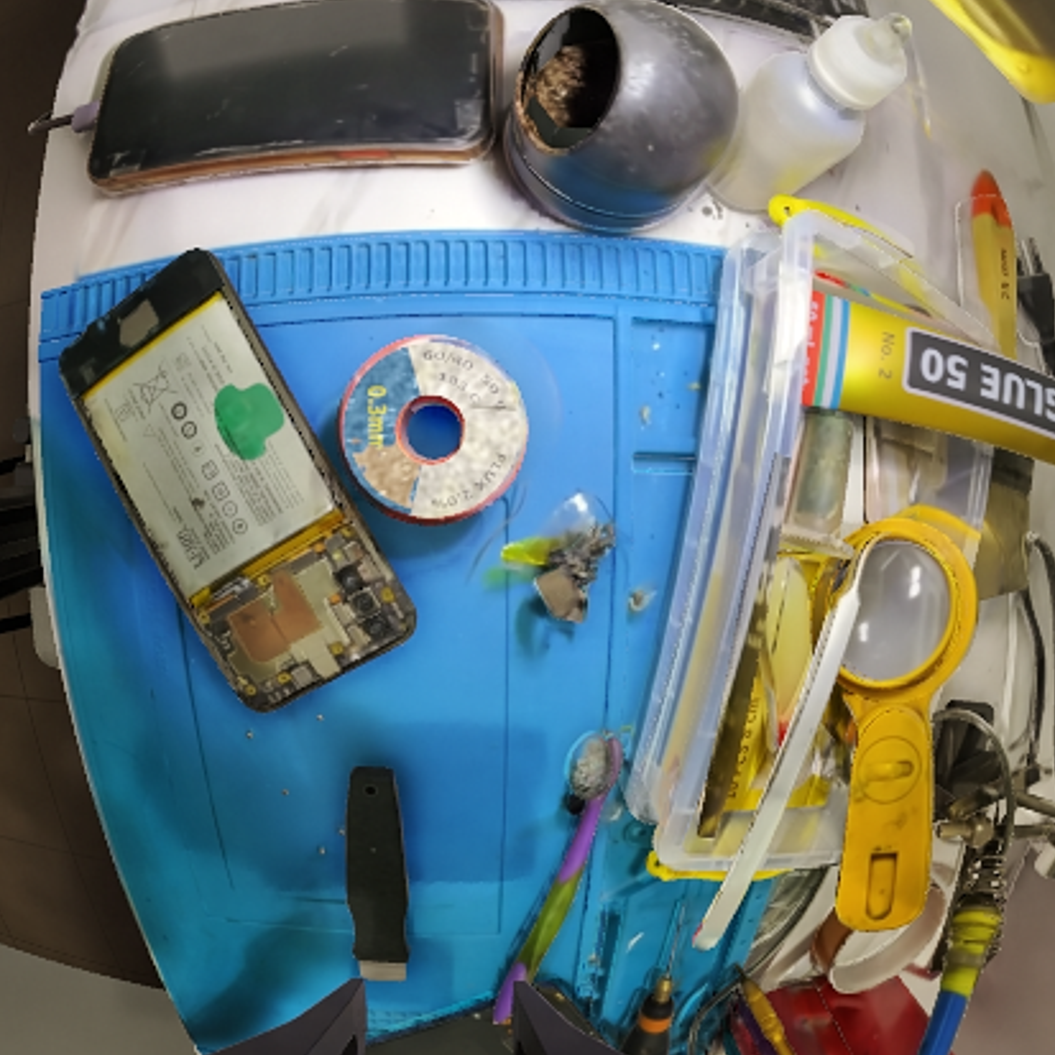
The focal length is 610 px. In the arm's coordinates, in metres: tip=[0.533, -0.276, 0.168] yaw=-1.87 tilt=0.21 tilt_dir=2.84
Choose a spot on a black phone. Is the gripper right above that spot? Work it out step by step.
Black phone: at (422, 93)
Going straight down, the gripper lands at: (448, 773)
Offset right in the image ≈ -0.008 m
Offset up in the image ≈ 0.248 m
Image right, in the arm's axes = (cos(yaw), sin(yaw)) = (cos(-1.87), sin(-1.87)) = (-0.295, -0.956)
Image up, in the arm's axes = (-sin(yaw), cos(yaw)) = (0.956, -0.295)
Move = offset right × image right + offset up × image up = -0.008 × (-0.295, -0.956) + 0.248 × (0.956, -0.295) = (0.239, -0.066) m
Goal = tip + move = (0.533, -0.276) + (0.239, -0.066) = (0.772, -0.342) m
Distance to move = √(0.239² + (-0.066)²) = 0.248 m
Lined up (within 0.02 m)? 0.248 ≥ 0.02, so no
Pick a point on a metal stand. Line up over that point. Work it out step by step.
Metal stand: at (979, 762)
Going straight down, the gripper lands at: (448, 773)
Offset right in the image ≈ 0.267 m
Offset up in the image ≈ -0.018 m
Image right, in the arm's axes = (cos(yaw), sin(yaw)) = (cos(-1.87), sin(-1.87)) = (-0.295, -0.956)
Image up, in the arm's axes = (-sin(yaw), cos(yaw)) = (0.956, -0.295)
Move = offset right × image right + offset up × image up = 0.267 × (-0.295, -0.956) + (-0.018) × (0.956, -0.295) = (-0.096, -0.250) m
Goal = tip + move = (0.533, -0.276) + (-0.096, -0.250) = (0.437, -0.526) m
Distance to move = √((-0.096)² + (-0.250)²) = 0.268 m
Lined up to begin with (within 0.02 m)? 0.268 ≥ 0.02, so no
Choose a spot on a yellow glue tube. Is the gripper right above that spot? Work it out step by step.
Yellow glue tube: at (892, 384)
Going straight down, the gripper lands at: (448, 773)
Offset right in the image ≈ 0.137 m
Offset up in the image ≈ 0.147 m
Image right, in the arm's axes = (cos(yaw), sin(yaw)) = (cos(-1.87), sin(-1.87)) = (-0.295, -0.956)
Image up, in the arm's axes = (-sin(yaw), cos(yaw)) = (0.956, -0.295)
Move = offset right × image right + offset up × image up = 0.137 × (-0.295, -0.956) + 0.147 × (0.956, -0.295) = (0.100, -0.174) m
Goal = tip + move = (0.533, -0.276) + (0.100, -0.174) = (0.633, -0.450) m
Distance to move = √(0.100² + (-0.174)²) = 0.201 m
Lined up (within 0.02 m)? 0.201 ≥ 0.02, so no
